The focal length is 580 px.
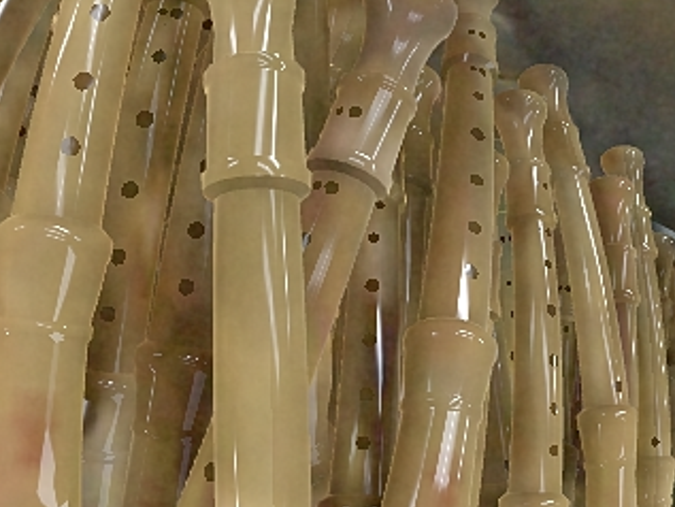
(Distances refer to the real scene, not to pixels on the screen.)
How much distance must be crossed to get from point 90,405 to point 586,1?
31.7 centimetres

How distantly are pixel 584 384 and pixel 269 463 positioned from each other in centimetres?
19.4

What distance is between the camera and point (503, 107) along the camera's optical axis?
0.282 m

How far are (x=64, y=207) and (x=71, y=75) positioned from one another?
0.109 feet

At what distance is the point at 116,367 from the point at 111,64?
0.086 meters

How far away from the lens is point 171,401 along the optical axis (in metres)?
0.156

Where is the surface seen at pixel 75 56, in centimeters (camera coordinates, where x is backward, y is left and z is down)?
(-12.8, 6.1, -5.1)

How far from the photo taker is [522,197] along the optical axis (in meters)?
0.260

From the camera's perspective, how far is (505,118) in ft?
0.923

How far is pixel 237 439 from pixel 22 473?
5.2cm

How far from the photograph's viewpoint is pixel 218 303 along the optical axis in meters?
0.121

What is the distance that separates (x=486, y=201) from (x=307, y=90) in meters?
0.072

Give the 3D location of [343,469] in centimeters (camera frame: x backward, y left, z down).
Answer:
(-18.1, -0.3, 7.0)

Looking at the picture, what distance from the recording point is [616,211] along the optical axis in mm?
306

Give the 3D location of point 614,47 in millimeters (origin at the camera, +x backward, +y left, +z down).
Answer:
(-313, -167, -128)

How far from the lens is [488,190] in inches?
7.95

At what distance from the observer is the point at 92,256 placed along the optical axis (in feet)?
0.413

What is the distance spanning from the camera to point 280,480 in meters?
0.111
